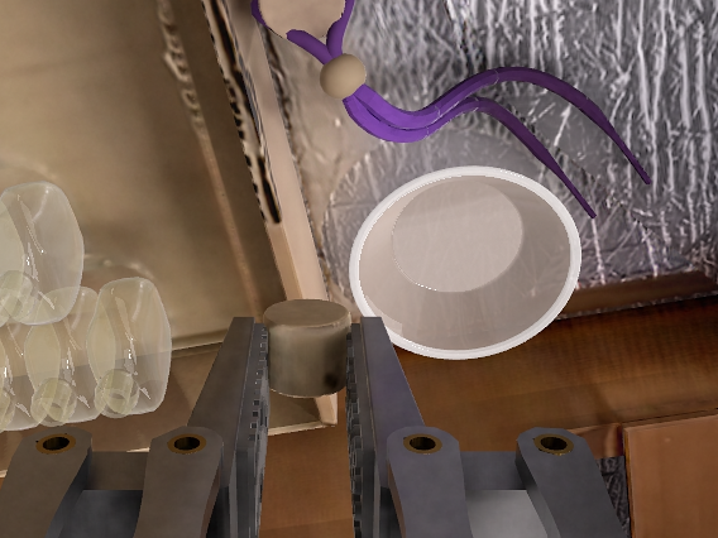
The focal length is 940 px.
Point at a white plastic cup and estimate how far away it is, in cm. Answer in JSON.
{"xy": [439, 260], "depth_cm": 30.4}
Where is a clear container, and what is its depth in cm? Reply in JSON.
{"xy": [42, 289], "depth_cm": 26.3}
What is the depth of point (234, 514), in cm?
15.1
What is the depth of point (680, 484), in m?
0.279
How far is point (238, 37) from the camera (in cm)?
22.5
